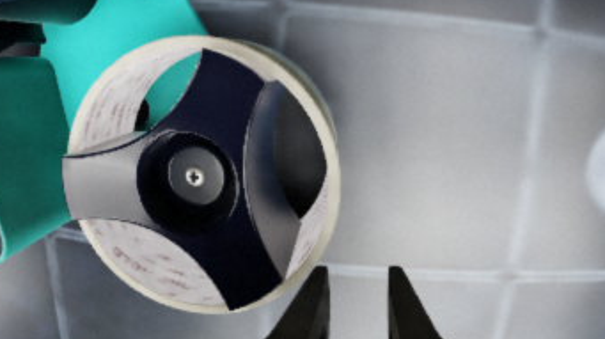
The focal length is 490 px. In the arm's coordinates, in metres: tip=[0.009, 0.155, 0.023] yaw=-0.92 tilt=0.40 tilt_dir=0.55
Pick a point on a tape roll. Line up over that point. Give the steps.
Tape roll: pixel (116, 89)
Going straight down, the gripper lands at: (356, 206)
Gap right in the picture ≈ -0.076 m
Gap up in the picture ≈ 0.049 m
Picture right, in the arm's axes = (cos(yaw), sin(yaw)) = (cos(-0.92), sin(-0.92)) = (0.606, -0.796)
Picture up, in the arm's axes = (-sin(yaw), cos(yaw)) = (0.796, 0.606)
Move = gap right × picture right + gap up × picture up = -0.076 × (0.606, -0.796) + 0.049 × (0.796, 0.606) = (-0.007, 0.090) m
Goal = tip + move = (0.009, 0.155) + (-0.007, 0.090) = (0.002, 0.245) m
Distance to move = √((-0.007)² + 0.090²) = 0.090 m
Lined up before the move (within 0.02 m)? 0.090 ≥ 0.02, so no
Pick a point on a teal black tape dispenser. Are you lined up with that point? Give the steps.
Teal black tape dispenser: pixel (243, 245)
Going straight down, the gripper lands at: (356, 206)
Gap right in the picture ≈ -0.032 m
Gap up in the picture ≈ 0.006 m, ignoring height (the point only appears below the landing spot because of the viewpoint)
Picture right, in the arm's axes = (cos(yaw), sin(yaw)) = (cos(-0.92), sin(-0.92)) = (0.606, -0.796)
Picture up, in the arm's axes = (-sin(yaw), cos(yaw)) = (0.796, 0.606)
Move = gap right × picture right + gap up × picture up = -0.032 × (0.606, -0.796) + 0.006 × (0.796, 0.606) = (-0.015, 0.029) m
Goal = tip + move = (0.009, 0.155) + (-0.015, 0.029) = (-0.006, 0.184) m
Distance to move = √((-0.015)² + 0.029²) = 0.033 m
Lined up (within 0.02 m)? 0.033 ≥ 0.02, so no
